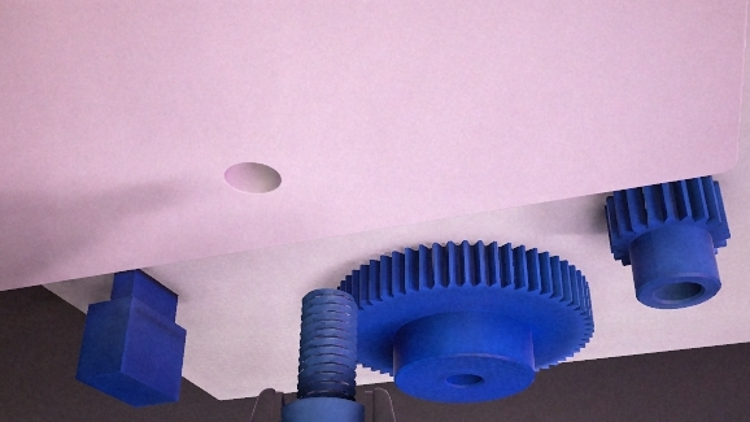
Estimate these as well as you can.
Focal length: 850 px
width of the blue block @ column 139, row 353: 24 mm
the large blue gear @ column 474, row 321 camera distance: 189 mm
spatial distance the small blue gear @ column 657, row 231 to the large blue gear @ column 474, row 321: 48 mm
